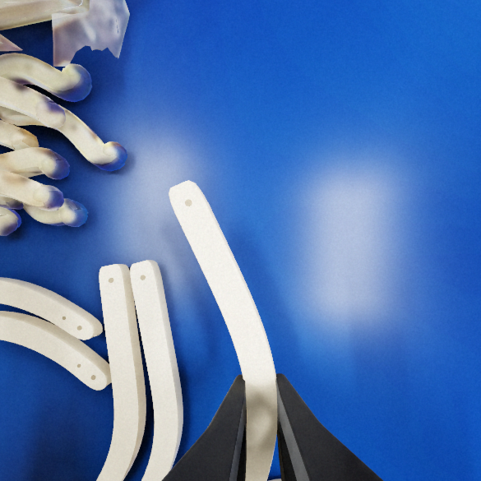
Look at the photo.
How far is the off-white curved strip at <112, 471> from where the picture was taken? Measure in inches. approximately 4.8 inches
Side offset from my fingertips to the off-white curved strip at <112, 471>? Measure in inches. left 2.7 inches
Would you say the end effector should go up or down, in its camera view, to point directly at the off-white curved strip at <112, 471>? down
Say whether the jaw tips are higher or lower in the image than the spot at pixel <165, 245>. lower
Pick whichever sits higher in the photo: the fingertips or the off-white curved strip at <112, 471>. the fingertips
